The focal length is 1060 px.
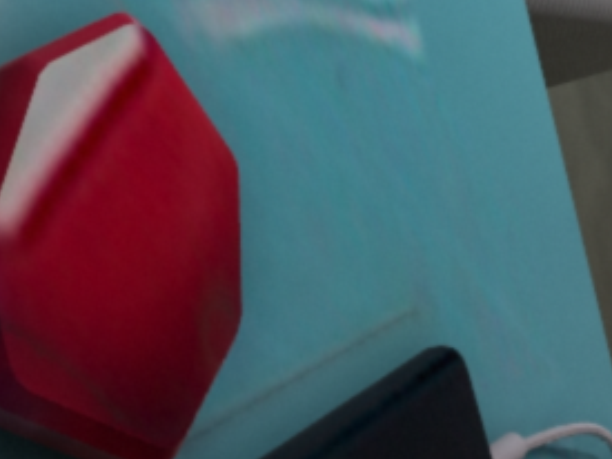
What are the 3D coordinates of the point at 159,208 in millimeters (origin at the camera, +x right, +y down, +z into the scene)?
(-26, -4, 188)

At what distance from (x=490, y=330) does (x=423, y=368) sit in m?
0.060

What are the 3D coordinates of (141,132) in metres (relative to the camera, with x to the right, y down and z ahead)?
(-0.029, -0.017, 0.188)

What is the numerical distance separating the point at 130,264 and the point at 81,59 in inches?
1.39

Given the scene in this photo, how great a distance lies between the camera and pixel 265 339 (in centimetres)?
22.8

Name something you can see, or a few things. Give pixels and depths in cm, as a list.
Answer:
- white cord (508,448): 29.1 cm

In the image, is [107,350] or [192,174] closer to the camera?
[107,350]

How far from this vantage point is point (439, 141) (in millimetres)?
311

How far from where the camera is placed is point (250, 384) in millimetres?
221

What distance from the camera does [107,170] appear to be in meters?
0.180

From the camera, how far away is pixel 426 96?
1.017ft

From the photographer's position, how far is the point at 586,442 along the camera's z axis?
35.5 cm

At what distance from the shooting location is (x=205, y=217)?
0.649ft

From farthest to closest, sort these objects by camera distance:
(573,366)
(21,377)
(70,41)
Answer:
(573,366) → (70,41) → (21,377)

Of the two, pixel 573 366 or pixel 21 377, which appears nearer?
pixel 21 377

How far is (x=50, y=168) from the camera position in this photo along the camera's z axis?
0.170 meters

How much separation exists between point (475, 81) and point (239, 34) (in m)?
0.120

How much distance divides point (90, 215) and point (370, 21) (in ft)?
0.458
